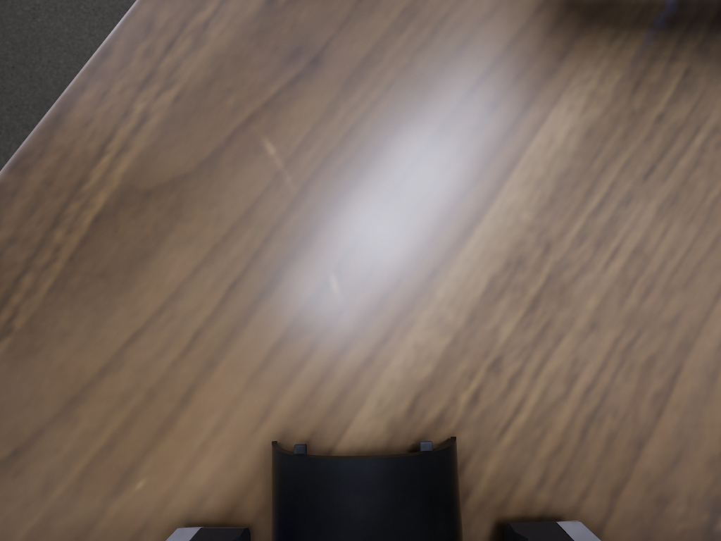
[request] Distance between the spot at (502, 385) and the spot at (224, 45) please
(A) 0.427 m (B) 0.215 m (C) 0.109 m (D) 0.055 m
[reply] (C)
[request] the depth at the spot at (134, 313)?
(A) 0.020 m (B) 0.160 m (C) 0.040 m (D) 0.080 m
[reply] (D)
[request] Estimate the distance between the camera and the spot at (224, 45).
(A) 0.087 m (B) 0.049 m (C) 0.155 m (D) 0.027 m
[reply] (A)
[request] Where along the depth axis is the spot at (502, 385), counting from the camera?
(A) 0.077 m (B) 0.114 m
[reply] (A)
